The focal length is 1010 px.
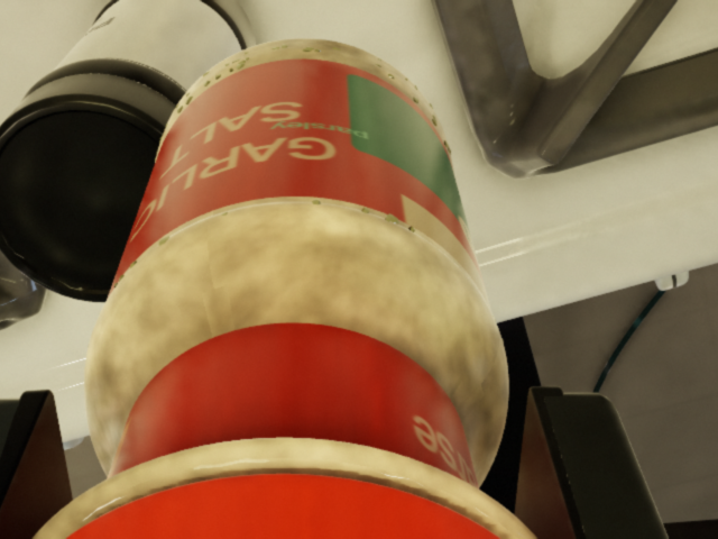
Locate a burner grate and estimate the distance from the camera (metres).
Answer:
[614,112], 0.288 metres

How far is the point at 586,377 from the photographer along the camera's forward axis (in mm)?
1462

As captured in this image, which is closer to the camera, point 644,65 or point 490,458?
point 490,458

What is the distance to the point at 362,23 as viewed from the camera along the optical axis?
28.2cm

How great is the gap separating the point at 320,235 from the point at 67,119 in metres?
0.106

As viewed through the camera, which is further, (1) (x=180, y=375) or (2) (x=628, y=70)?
(2) (x=628, y=70)

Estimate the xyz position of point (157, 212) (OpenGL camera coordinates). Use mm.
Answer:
(-22, 6, -109)

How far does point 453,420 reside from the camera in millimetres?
91

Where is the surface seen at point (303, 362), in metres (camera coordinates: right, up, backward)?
(-0.005, -0.008, -0.084)

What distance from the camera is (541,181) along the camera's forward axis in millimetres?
305

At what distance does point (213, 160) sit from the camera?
0.368 feet

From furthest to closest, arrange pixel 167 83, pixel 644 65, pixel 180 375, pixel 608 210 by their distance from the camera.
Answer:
pixel 608 210 → pixel 644 65 → pixel 167 83 → pixel 180 375

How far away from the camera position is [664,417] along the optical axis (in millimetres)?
1499

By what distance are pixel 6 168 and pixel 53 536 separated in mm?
134

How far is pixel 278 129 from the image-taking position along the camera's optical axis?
115 millimetres

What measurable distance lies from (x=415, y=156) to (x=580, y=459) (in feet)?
0.173

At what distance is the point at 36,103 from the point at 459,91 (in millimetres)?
139

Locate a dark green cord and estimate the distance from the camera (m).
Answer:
(656, 297), 1.376 m

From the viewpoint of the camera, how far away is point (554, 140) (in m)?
0.266
